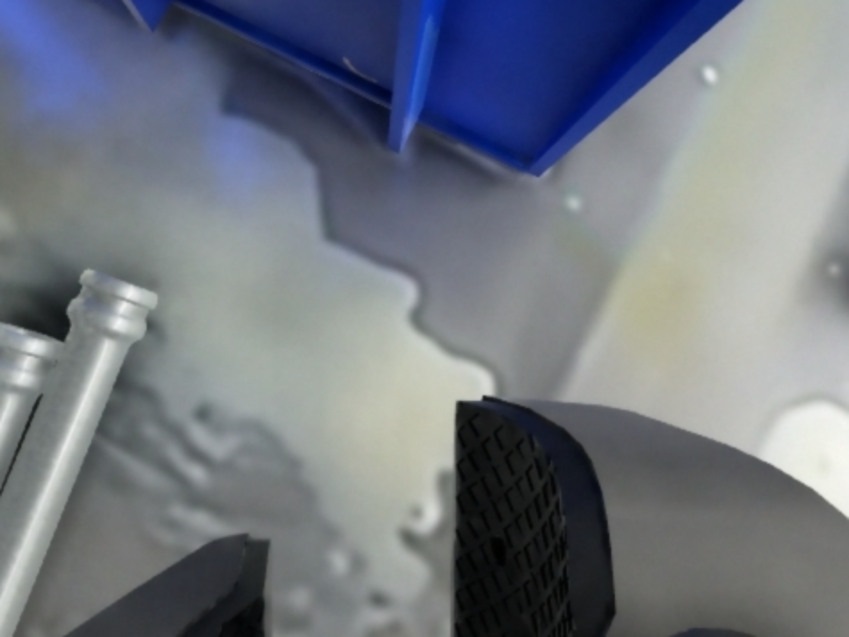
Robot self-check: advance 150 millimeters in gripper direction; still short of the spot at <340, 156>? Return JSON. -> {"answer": false}
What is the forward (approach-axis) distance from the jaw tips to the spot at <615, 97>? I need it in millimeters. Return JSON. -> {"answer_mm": 13}
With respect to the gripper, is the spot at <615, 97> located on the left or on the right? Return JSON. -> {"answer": "right"}
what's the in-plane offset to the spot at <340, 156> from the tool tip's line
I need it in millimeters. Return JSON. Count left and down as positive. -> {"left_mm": 6, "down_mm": -54}
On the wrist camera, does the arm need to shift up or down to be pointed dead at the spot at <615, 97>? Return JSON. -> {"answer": "up"}
